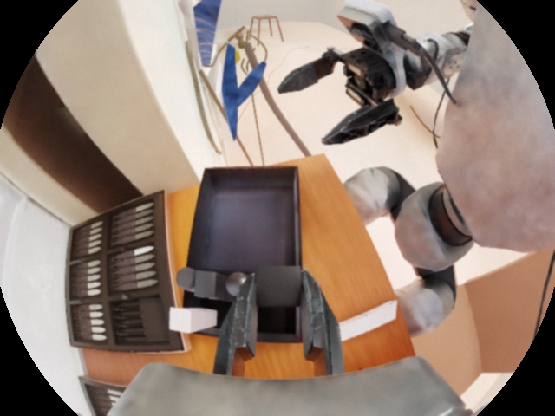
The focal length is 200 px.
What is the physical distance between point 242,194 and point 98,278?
10.53 inches

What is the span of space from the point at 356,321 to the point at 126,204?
14.02 inches

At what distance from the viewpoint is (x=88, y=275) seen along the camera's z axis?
0.199 metres

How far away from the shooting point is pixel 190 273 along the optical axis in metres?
0.154

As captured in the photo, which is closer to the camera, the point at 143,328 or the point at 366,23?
the point at 366,23

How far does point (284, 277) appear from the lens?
107 mm

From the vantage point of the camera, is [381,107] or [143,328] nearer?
[381,107]

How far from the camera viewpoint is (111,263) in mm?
212

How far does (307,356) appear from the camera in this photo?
0.079 m

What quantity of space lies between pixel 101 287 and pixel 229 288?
0.724 ft

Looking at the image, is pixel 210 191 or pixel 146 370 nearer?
pixel 146 370

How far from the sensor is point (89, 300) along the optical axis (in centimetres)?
17.6

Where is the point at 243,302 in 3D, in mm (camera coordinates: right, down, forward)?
(-17, 46, 89)

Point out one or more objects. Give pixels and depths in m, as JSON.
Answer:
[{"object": "square black lipstick tube", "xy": [284, 293], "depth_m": 0.103}, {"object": "black tool case", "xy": [138, 314], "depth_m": 0.186}, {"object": "knife", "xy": [133, 276], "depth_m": 0.204}, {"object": "square white lipstick tube", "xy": [375, 316], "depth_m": 0.180}]

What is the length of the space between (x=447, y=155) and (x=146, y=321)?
0.404m

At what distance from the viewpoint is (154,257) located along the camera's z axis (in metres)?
0.222

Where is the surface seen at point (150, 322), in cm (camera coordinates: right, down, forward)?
(-15.8, 14.3, 18.3)

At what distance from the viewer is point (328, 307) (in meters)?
0.089
